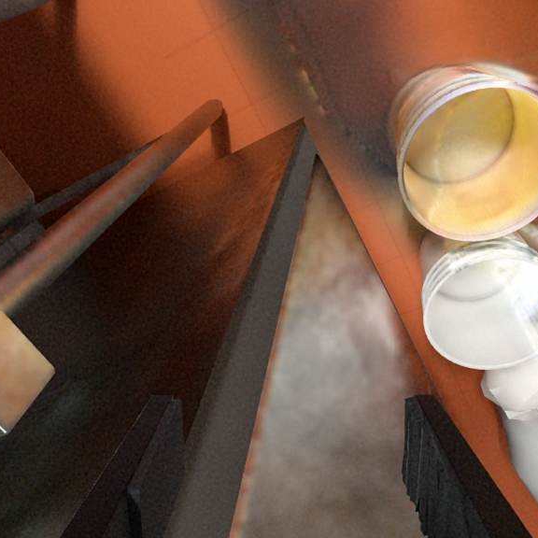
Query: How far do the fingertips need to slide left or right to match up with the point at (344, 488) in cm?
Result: Right 4.7 cm
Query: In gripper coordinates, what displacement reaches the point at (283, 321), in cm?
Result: Left 0.8 cm, then down 5.8 cm, then forward 29.3 cm
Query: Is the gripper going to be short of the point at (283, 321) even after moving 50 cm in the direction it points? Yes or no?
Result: No
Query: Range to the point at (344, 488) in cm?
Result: 44.5 cm
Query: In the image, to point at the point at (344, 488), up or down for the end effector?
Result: Down
